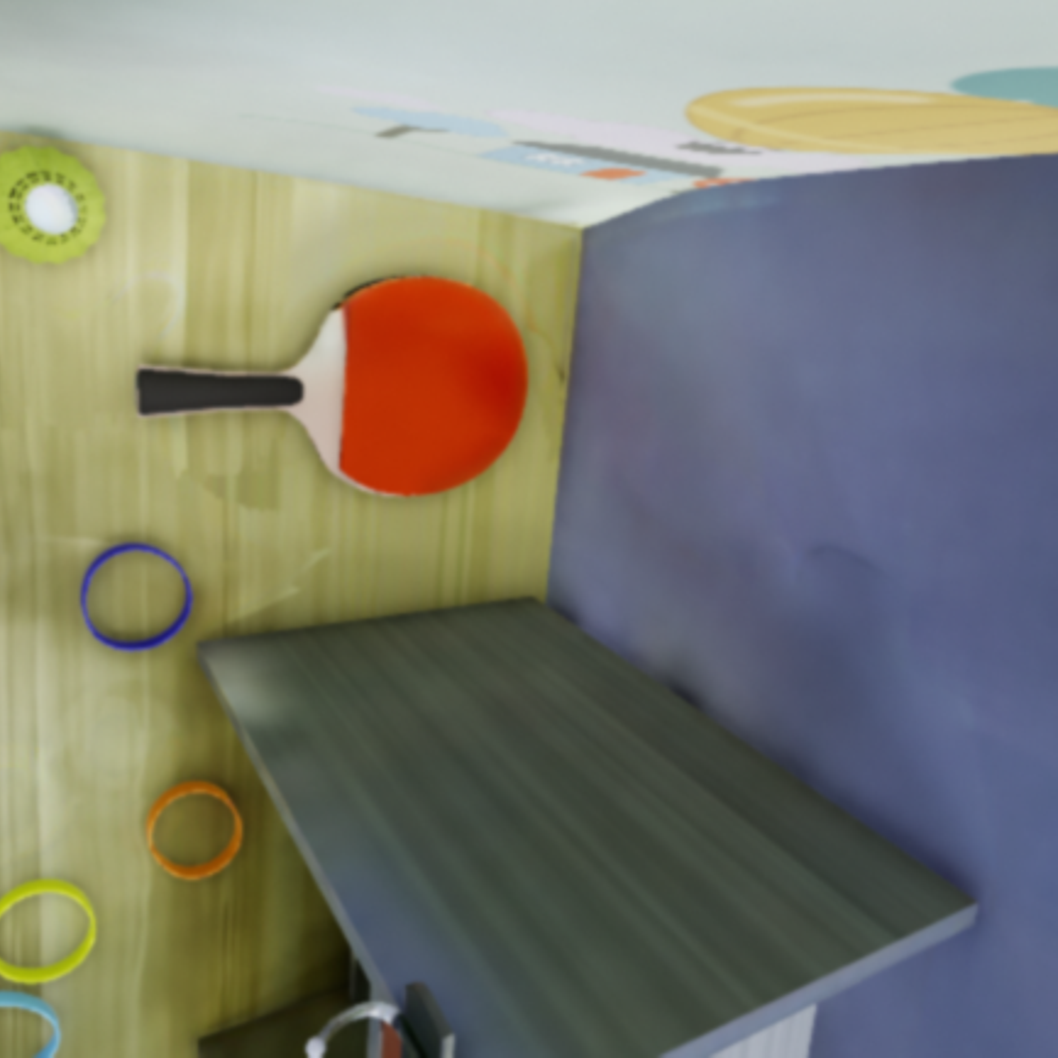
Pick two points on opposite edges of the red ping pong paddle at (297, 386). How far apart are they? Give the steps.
Physical size ~ 26.3 cm
Edge pixels: (134, 386), (527, 386)
Size in the image = 527 - 134 = 393 px
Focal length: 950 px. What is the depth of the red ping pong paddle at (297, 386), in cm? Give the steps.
Depth = focal length * physical size / size in the image = 950 * 26.3 / 393 = 63.6 cm
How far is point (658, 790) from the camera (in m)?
0.495
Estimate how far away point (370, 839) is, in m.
0.435
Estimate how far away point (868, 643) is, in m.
0.477
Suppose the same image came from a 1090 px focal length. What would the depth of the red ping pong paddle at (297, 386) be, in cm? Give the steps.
Depth = focal length * physical size / size in the image = 1090 * 26.3 / 393 = 72.9 cm
